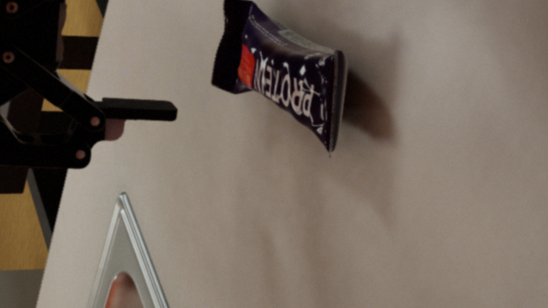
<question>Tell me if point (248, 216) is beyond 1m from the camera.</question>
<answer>no</answer>
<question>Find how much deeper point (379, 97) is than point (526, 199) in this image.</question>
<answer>0.100m</answer>
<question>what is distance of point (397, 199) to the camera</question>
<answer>0.572m</answer>
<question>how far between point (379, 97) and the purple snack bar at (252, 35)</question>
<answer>0.096m</answer>
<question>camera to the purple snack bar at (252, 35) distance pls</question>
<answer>0.655m</answer>
